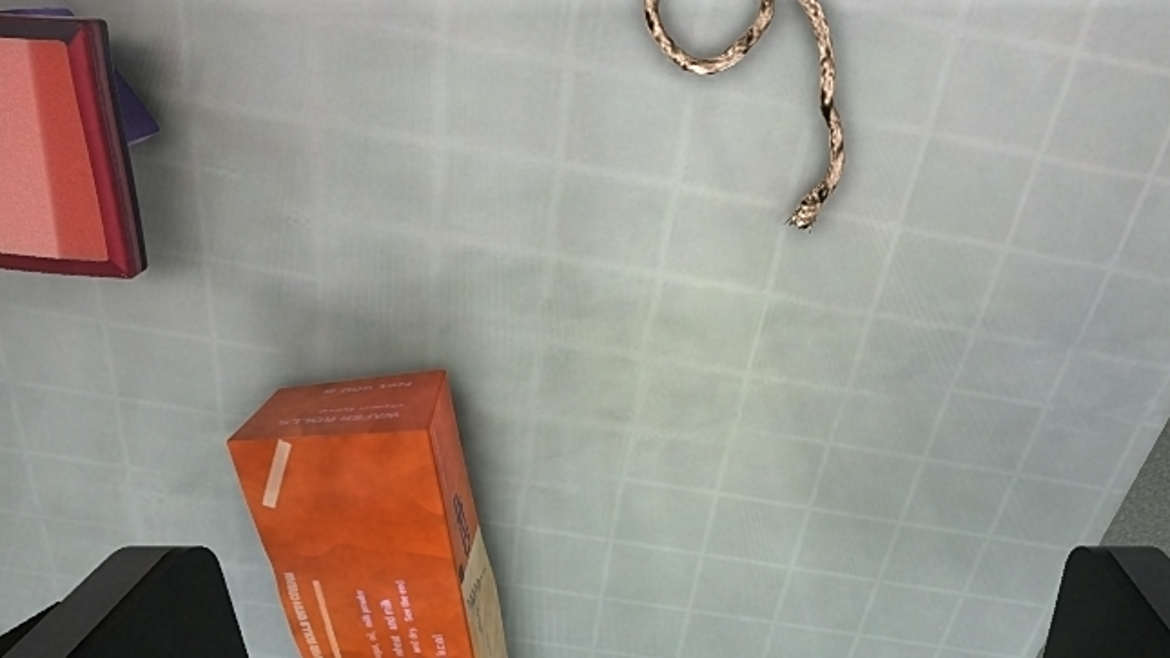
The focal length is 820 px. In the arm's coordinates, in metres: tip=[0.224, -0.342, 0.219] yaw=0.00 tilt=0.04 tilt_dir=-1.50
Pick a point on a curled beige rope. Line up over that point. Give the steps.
Curled beige rope: pixel (829, 111)
Going straight down, the gripper lands at: (679, 132)
Offset right in the image ≈ 0.057 m
Offset up in the image ≈ 0.009 m
Image right, in the arm's axes = (cos(yaw), sin(yaw)) = (cos(0.00), sin(0.00)) = (1.000, 0.000)
Image up, in the arm's axes = (-sin(yaw), cos(yaw)) = (0.000, 1.000)
Move = offset right * image right + offset up * image up = 0.057 * (1.000, 0.000) + 0.009 * (0.000, 1.000) = (0.057, 0.009) m
Target = tip + move = (0.224, -0.342) + (0.057, 0.009) = (0.281, -0.333) m
Length of the move = sqrt(0.057^2 + 0.009^2) = 0.058 m
Lined up before the move (within 0.02 m)? 0.058 >= 0.02, so no
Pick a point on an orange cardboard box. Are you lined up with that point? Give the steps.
Orange cardboard box: pixel (396, 606)
Going straight down, the gripper lands at: (679, 132)
Offset right in the image ≈ -0.129 m
Offset up in the image ≈ -0.201 m
Image right, in the arm's axes = (cos(yaw), sin(yaw)) = (cos(0.00), sin(0.00)) = (1.000, 0.000)
Image up, in the arm's axes = (-sin(yaw), cos(yaw)) = (0.000, 1.000)
Move = offset right * image right + offset up * image up = -0.129 * (1.000, 0.000) + (-0.201) * (0.000, 1.000) = (-0.129, -0.201) m
Target = tip + move = (0.224, -0.342) + (-0.129, -0.201) = (0.095, -0.543) m
Length of the move = sqrt((-0.129)^2 + (-0.201)^2) = 0.239 m
Lined up (within 0.02 m)? 0.239 >= 0.02, so no
